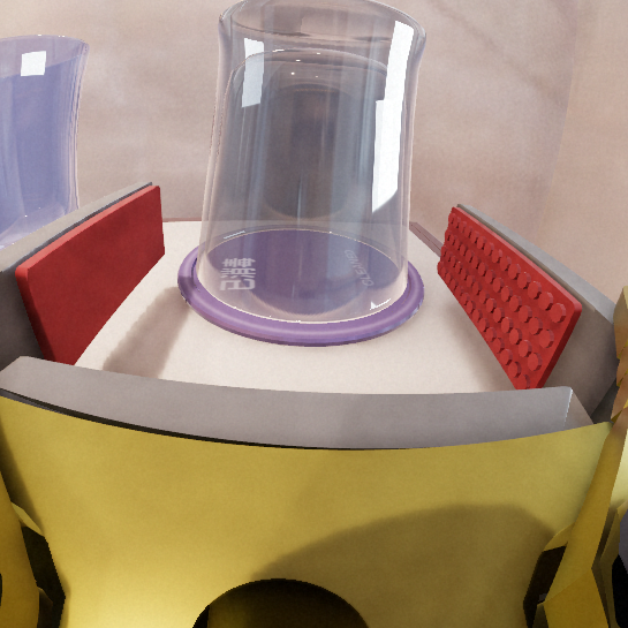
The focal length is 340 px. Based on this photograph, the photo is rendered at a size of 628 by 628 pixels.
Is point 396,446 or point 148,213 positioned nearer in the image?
point 396,446

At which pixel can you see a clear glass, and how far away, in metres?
[311, 152], 0.072 metres

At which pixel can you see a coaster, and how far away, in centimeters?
[370,324], 9.3 centimeters

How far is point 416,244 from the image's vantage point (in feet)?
0.521

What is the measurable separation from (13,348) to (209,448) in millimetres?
44

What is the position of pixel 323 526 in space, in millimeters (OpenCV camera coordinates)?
(0, 11, 15)

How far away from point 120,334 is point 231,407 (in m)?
0.078

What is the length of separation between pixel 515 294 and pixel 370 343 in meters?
0.042

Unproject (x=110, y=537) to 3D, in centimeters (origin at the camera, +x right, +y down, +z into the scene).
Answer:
(-1.0, 1.2, 1.3)

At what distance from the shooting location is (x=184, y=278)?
0.351 ft

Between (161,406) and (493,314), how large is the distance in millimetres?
66

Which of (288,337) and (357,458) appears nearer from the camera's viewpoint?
(357,458)

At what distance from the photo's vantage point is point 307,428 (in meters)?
0.022

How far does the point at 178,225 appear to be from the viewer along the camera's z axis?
15.7 centimetres

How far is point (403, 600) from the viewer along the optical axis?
1.2 cm

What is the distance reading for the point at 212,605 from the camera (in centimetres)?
1.5

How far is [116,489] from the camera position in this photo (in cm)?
1.5

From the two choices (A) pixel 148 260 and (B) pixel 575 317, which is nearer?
(B) pixel 575 317

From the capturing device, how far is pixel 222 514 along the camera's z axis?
0.015m
